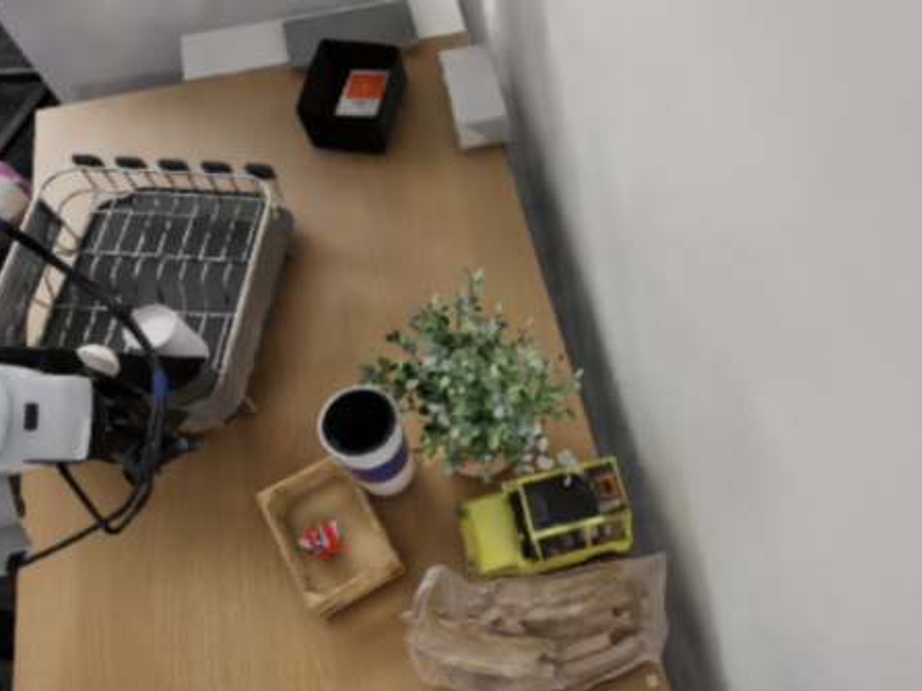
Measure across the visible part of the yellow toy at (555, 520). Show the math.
Physical span ≈ 19.9 cm
Opposite edges: (464, 542), (628, 503)
Span in pixels = √((628 − 464)² + (542 − 503)²) = 169 px
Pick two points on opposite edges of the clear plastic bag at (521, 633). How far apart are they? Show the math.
Physical span ≈ 29.4 cm
Opposite edges: (404, 641), (668, 624)
Span in pixels = √((668 − 404)² + (641 − 624)²) = 265 px
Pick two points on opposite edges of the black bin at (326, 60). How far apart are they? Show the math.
Physical span ≈ 18.5 cm
Opposite edges: (335, 150), (367, 43)
Span in pixels = √((367 − 335)² + (150 − 43)²) = 112 px
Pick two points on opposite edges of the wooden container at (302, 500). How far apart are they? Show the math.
Physical span ≈ 16.5 cm
Opposite edges: (296, 474), (360, 595)
Span in pixels = √((360 − 296)² + (595 − 474)²) = 137 px
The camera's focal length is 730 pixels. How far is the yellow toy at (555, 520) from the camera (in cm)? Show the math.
Distance = focal length × physical span ÷ span in pixels = 730 × 19.9 ÷ 169 = 86.0 cm
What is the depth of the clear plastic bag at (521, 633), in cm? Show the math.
Distance = focal length × physical span ÷ span in pixels = 730 × 29.4 ÷ 265 = 81.0 cm
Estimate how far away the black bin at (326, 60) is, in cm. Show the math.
Distance = focal length × physical span ÷ span in pixels = 730 × 18.5 ÷ 112 = 120.6 cm
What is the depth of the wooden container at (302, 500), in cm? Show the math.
Distance = focal length × physical span ÷ span in pixels = 730 × 16.5 ÷ 137 = 87.9 cm
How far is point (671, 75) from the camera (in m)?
0.58
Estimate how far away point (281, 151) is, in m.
1.17
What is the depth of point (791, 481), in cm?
54.0
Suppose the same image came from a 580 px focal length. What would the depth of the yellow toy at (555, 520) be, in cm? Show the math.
Distance = focal length × physical span ÷ span in pixels = 580 × 19.9 ÷ 169 = 68.3 cm
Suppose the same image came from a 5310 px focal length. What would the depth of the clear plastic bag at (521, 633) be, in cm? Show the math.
Distance = focal length × physical span ÷ span in pixels = 5310 × 29.4 ÷ 265 = 589.1 cm
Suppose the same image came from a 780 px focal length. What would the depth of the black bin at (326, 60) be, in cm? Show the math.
Distance = focal length × physical span ÷ span in pixels = 780 × 18.5 ÷ 112 = 128.8 cm
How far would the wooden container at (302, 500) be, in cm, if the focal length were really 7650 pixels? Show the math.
Distance = focal length × physical span ÷ span in pixels = 7650 × 16.5 ÷ 137 = 921.4 cm
